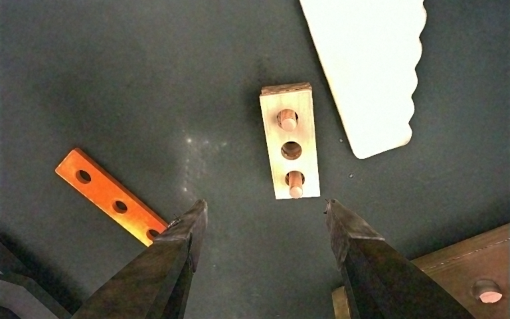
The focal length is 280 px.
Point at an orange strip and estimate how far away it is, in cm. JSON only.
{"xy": [137, 224], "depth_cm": 23.5}
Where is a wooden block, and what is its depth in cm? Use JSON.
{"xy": [301, 107], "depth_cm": 15.8}
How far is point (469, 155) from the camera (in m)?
0.18
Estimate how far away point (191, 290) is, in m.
0.27
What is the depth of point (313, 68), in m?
0.17
